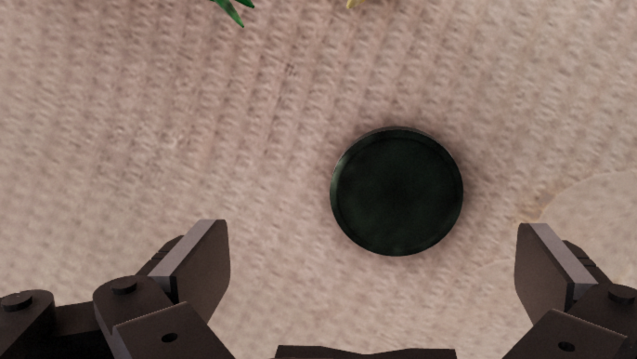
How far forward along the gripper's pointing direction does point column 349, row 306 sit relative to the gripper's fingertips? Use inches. About 3 inches.
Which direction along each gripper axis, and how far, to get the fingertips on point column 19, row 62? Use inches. Move 6 inches to the left, 2 inches up and 3 inches forward.
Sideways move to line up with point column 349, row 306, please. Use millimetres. I'd say 11 millimetres to the left.
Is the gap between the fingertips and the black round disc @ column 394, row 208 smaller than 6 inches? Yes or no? Yes
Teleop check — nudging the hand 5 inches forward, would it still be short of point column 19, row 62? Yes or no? No
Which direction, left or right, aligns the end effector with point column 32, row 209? My answer: left.
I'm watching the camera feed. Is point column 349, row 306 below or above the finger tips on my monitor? In the shot, point column 349, row 306 is below the finger tips.
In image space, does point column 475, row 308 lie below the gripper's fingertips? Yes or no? Yes.
